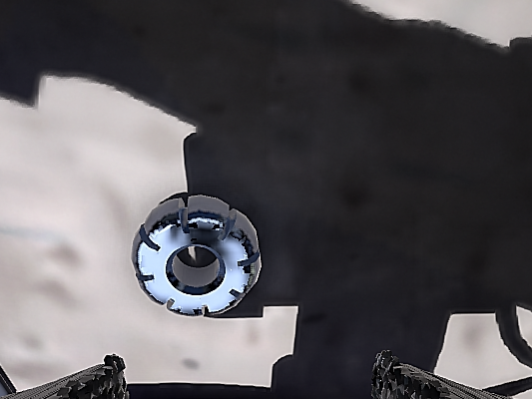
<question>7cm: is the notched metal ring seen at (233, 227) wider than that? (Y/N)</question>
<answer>N</answer>
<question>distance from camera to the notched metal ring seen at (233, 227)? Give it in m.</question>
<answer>0.175m</answer>
